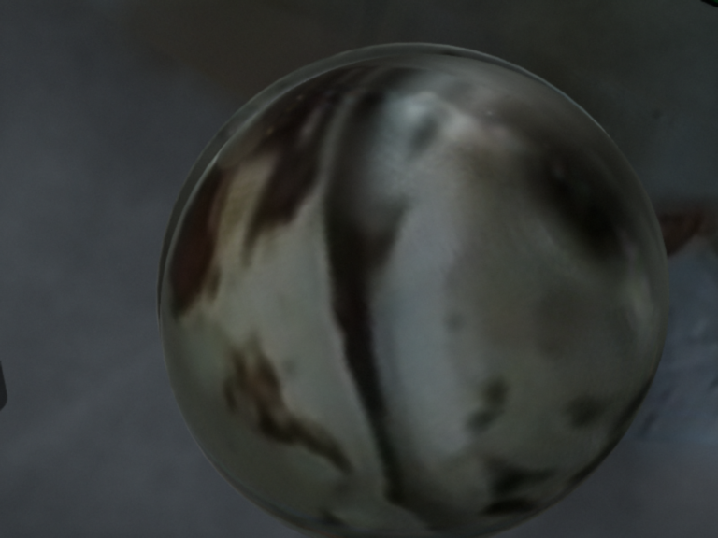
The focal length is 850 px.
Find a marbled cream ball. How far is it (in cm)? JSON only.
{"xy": [322, 319], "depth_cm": 11.3}
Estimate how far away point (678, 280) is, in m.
0.248
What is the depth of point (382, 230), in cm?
11.2
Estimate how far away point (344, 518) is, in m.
0.125
